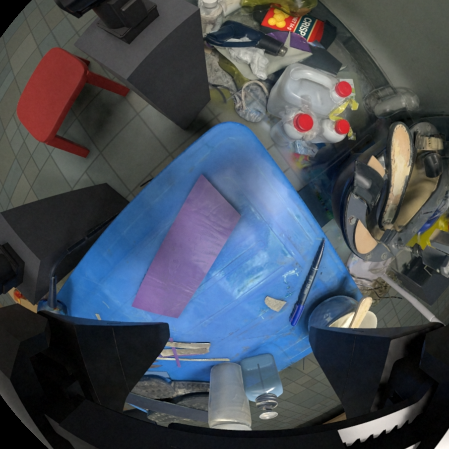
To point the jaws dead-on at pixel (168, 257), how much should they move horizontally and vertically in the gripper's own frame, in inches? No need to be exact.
4in left; 1in up.
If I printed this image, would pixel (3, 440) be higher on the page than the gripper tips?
No.
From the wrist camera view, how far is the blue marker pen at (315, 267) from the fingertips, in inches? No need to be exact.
8in.
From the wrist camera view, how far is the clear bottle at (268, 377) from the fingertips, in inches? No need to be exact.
10in.
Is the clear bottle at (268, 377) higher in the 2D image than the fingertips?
No.
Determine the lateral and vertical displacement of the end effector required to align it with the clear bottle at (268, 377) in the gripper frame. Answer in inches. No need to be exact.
1in right; 7in down.
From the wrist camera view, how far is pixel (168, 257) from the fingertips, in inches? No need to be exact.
7in.
